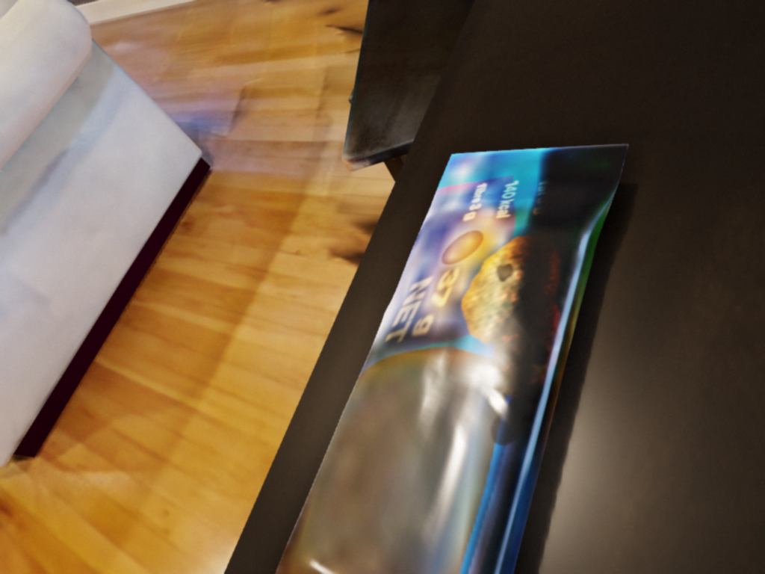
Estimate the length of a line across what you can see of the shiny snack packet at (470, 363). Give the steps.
Physical size ≈ 4.1 cm
Edge pixels: (375, 338), (559, 388)
Size in the image = √((559 - 375)² + (388 - 338)²) = 191 px
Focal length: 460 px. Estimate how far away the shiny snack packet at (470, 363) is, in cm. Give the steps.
Depth = focal length · physical size / size in the image = 460 · 4.1 / 191 = 9.9 cm
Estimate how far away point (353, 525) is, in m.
0.09
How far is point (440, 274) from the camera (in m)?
0.11
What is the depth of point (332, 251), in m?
1.18
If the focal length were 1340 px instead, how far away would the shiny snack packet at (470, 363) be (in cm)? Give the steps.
Depth = focal length · physical size / size in the image = 1340 · 4.1 / 191 = 28.8 cm
